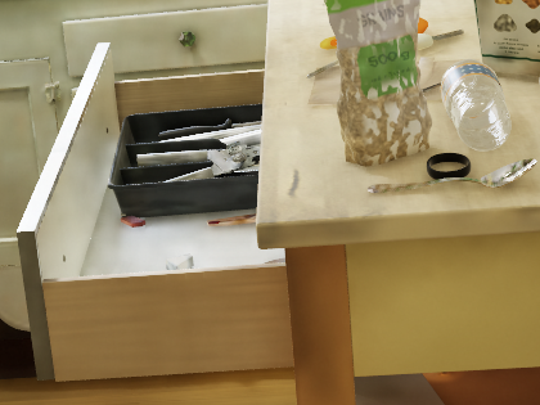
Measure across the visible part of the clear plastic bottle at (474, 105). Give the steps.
Real size ≈ 6.6 cm
Opposite edges: (447, 115), (503, 96)
Size in the image = √((503 - 447)² + (115 - 96)²) = 59 px
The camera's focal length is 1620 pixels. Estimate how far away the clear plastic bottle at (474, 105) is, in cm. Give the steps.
Distance = focal length × real size / size in the image = 1620 × 6.6 / 59 = 181.2 cm
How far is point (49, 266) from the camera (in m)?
1.816
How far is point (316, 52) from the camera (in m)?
2.173
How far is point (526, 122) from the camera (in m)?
1.799
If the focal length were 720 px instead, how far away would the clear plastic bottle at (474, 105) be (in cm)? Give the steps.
Distance = focal length × real size / size in the image = 720 × 6.6 / 59 = 80.5 cm
